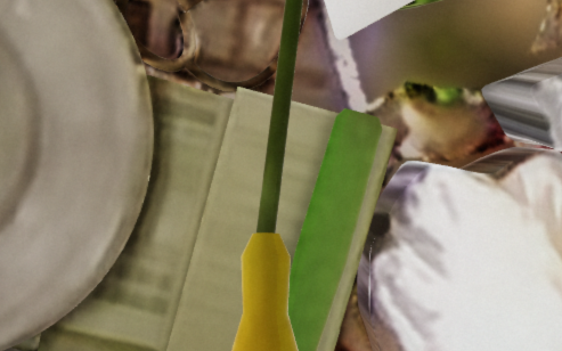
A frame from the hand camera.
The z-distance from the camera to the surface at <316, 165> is 17.2 centimetres.
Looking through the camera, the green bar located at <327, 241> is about 16.3 centimetres away.
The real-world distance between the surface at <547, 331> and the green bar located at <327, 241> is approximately 7.3 centimetres.
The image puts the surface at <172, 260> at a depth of 17.6 centimetres.
